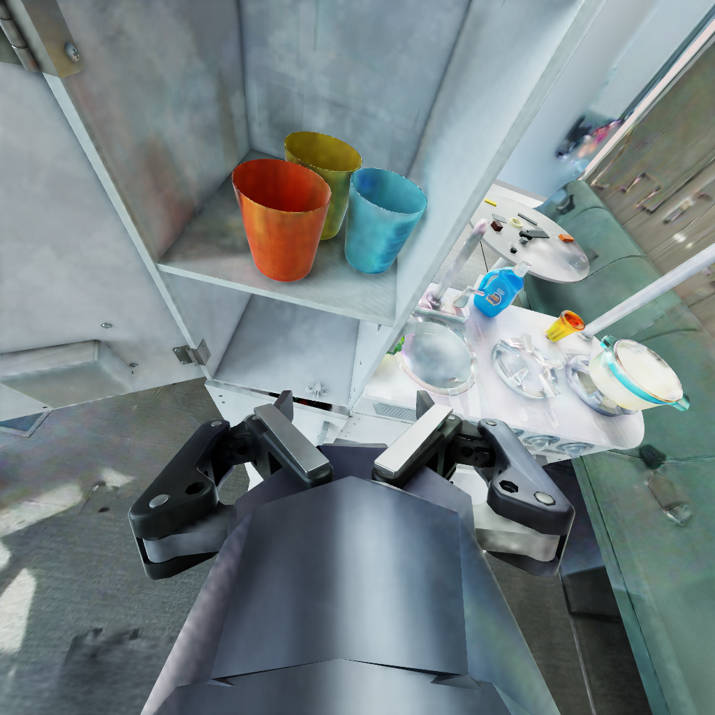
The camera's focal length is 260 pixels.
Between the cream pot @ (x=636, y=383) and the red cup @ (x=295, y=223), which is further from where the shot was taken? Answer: the cream pot
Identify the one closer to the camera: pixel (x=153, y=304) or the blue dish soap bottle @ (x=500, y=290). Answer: pixel (x=153, y=304)
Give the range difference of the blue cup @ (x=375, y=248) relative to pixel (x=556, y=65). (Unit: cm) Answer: 15 centimetres
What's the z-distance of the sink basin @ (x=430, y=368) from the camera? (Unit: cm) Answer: 54 centimetres
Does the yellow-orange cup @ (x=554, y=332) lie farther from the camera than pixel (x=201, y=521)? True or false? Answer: true
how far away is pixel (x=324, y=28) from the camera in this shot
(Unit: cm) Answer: 29 centimetres
